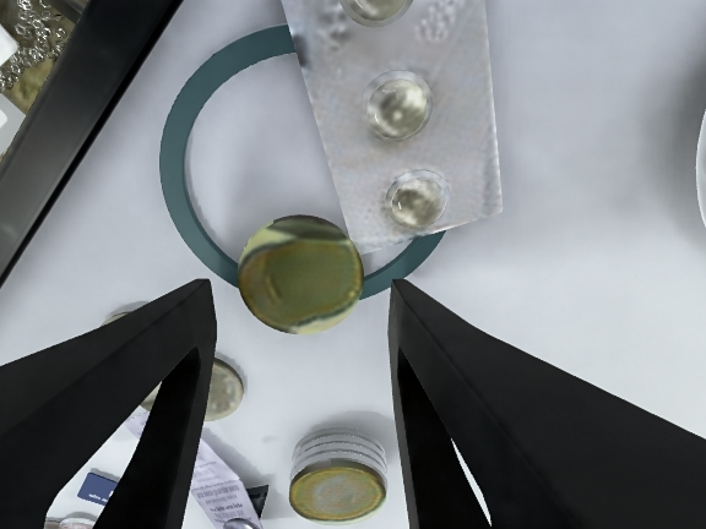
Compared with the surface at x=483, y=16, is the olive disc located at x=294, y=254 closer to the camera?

no

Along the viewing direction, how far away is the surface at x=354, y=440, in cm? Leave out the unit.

13.9

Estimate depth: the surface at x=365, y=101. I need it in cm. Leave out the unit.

8.9

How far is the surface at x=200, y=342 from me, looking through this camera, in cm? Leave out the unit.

9.4

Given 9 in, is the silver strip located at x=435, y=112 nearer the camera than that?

yes

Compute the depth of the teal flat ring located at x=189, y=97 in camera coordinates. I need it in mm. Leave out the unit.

90

